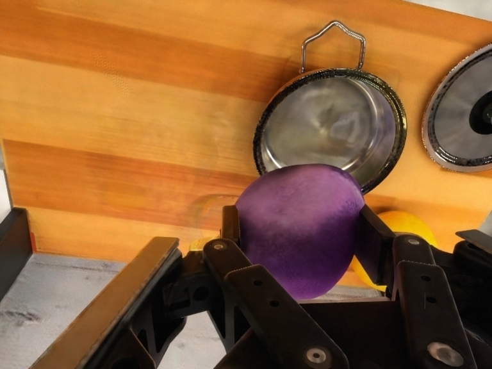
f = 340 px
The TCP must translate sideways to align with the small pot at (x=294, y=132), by 1.6 cm right.
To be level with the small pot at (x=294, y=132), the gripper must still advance 9.4 cm.
